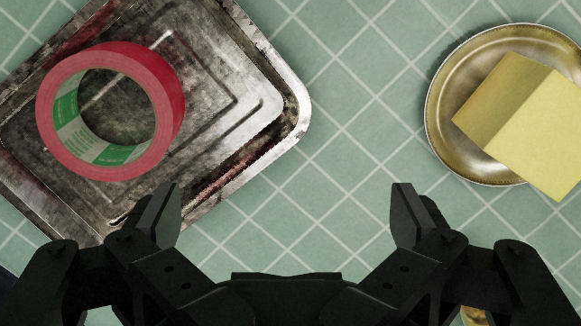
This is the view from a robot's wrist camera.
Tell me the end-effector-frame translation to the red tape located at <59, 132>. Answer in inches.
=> Left 6.6 inches, down 1.1 inches, forward 6.2 inches
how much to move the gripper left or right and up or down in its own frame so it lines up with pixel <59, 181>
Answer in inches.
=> Left 7.7 inches, down 3.5 inches
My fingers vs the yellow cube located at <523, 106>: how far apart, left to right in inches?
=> Right 6.3 inches
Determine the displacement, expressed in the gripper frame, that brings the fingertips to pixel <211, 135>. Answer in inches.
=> Left 2.4 inches, down 1.8 inches, forward 7.8 inches
